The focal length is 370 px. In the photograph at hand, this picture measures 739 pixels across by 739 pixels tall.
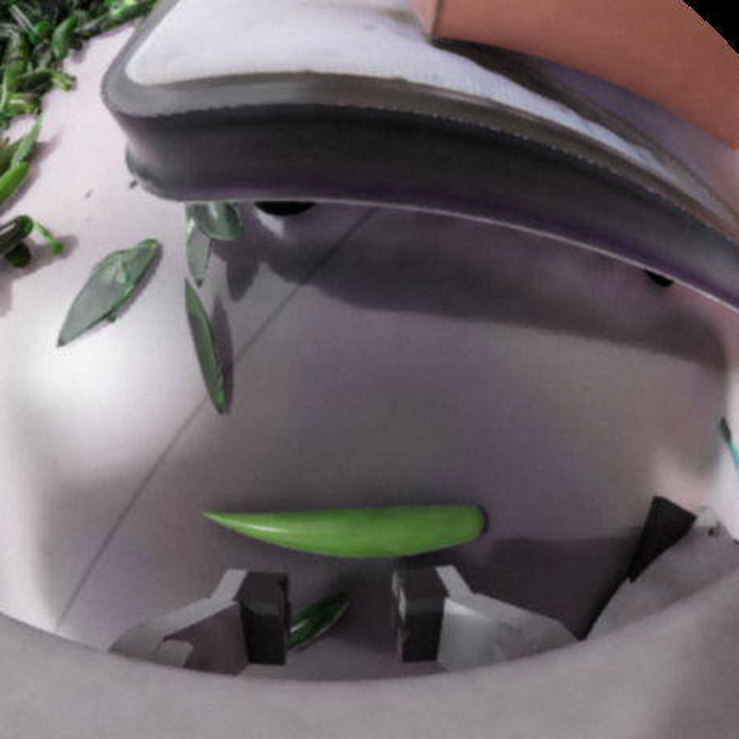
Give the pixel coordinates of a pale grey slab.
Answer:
(230, 88)

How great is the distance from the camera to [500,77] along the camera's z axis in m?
0.074

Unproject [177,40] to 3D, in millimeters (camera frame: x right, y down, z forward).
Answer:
(-52, -99, 67)

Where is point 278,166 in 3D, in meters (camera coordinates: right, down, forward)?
(-0.022, -0.054, 0.084)

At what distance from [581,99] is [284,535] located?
0.579ft

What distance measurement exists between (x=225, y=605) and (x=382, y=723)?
4.6 cm

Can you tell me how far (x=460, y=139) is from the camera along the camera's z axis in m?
0.073

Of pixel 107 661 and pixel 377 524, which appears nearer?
pixel 107 661

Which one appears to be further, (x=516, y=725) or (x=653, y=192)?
(x=653, y=192)

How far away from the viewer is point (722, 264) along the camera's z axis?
0.093 metres

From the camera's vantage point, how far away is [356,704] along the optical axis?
0.086ft

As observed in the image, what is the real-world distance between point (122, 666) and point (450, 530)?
12.3 cm

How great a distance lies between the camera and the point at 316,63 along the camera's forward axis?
68mm

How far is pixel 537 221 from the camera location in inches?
3.87

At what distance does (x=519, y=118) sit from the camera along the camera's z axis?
7.1 cm

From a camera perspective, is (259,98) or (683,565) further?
(683,565)

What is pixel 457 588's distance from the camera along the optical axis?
0.219 feet
